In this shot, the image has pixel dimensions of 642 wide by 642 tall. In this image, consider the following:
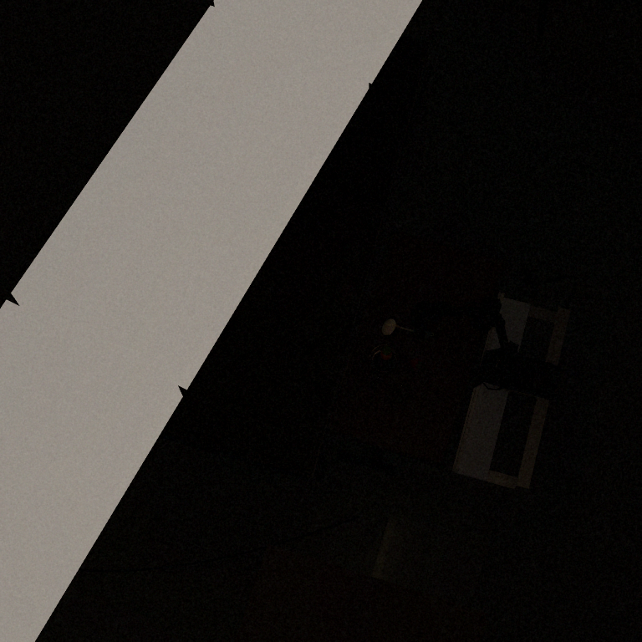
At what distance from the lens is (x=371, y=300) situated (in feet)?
12.290

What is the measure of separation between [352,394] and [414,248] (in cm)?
56.6

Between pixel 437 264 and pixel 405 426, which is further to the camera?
pixel 437 264

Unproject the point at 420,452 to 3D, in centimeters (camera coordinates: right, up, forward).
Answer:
(31.3, -41.3, 352.1)

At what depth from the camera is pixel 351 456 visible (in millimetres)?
4206

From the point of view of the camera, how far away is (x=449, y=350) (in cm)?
365.9

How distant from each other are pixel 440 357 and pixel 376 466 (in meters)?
0.692

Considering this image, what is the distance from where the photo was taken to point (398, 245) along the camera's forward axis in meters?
3.827

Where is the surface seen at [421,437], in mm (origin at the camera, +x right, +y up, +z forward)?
(318, -368, 3541)

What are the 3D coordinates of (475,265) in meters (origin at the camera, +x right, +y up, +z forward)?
(0.519, 0.187, 3.782)

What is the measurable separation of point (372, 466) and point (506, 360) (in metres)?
0.904

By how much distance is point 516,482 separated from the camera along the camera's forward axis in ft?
11.470

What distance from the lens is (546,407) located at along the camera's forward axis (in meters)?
3.553

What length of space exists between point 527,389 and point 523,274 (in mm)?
422

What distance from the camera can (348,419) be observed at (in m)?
3.578

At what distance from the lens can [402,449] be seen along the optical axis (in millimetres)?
3528

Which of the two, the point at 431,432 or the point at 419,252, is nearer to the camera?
the point at 431,432

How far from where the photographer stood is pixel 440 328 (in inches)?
145.39

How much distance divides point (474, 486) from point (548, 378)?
1.369ft

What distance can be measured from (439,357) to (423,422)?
0.230m
